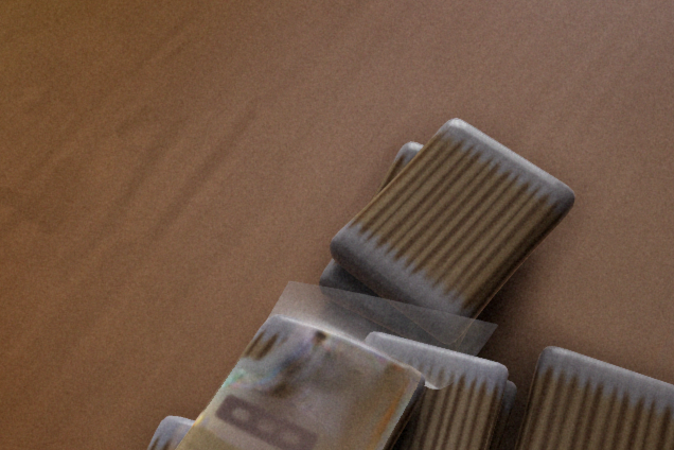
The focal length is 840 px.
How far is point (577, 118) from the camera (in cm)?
33.2
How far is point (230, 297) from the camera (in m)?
0.32
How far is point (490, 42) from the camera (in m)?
0.35
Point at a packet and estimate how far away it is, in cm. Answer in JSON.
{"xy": [428, 231], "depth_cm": 28.2}
